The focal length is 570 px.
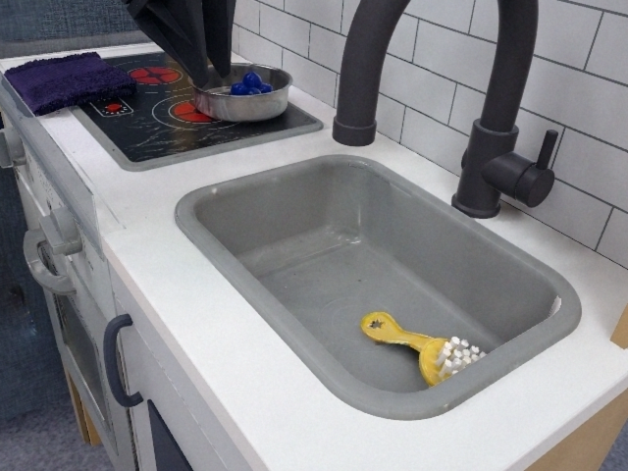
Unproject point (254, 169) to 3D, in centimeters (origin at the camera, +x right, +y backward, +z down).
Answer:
(-4.8, -46.2, -5.4)

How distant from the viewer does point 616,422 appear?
1.300ft

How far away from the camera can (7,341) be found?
0.915m

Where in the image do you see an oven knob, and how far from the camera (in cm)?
(65, 240), 46.3 cm

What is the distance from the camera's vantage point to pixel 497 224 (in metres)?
0.415

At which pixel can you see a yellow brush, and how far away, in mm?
(445, 355), 352 mm

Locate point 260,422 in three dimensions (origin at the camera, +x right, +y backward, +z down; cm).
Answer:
(-2.4, -25.6, 8.4)

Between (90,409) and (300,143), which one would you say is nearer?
(300,143)

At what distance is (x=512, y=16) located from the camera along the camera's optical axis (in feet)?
1.134

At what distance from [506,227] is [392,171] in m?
0.103

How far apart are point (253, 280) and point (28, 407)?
0.862 meters

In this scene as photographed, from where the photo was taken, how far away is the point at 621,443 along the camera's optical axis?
3.422ft

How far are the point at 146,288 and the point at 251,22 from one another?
0.444 meters

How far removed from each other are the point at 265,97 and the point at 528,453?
372 millimetres

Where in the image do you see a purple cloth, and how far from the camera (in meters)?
[91,75], 0.562 meters

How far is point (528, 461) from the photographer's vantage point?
26.1 centimetres

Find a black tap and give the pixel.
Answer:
(536, 181)

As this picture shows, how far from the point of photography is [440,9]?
0.443 m

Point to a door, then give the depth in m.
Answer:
[152,395], 0.418 m

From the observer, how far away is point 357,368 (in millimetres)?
376

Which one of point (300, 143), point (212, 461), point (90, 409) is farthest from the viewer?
point (90, 409)

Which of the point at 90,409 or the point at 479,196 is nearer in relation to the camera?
the point at 479,196
